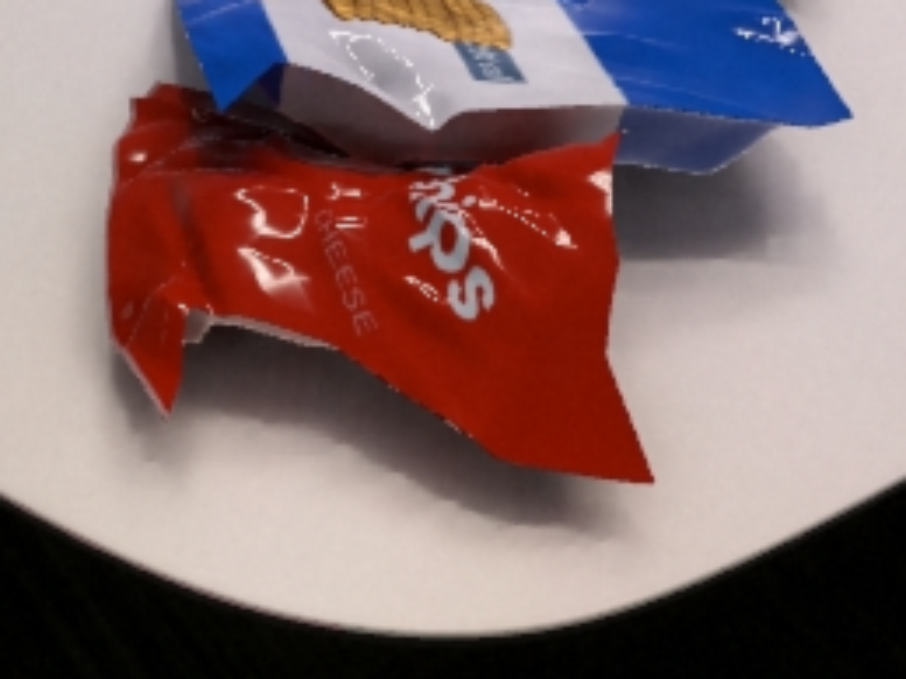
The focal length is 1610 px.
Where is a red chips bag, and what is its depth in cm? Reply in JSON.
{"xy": [351, 239], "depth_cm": 39.4}
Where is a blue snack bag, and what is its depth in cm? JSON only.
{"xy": [484, 68], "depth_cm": 42.0}
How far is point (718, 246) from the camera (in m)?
0.457
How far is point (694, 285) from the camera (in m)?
0.447
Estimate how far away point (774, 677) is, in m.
1.251
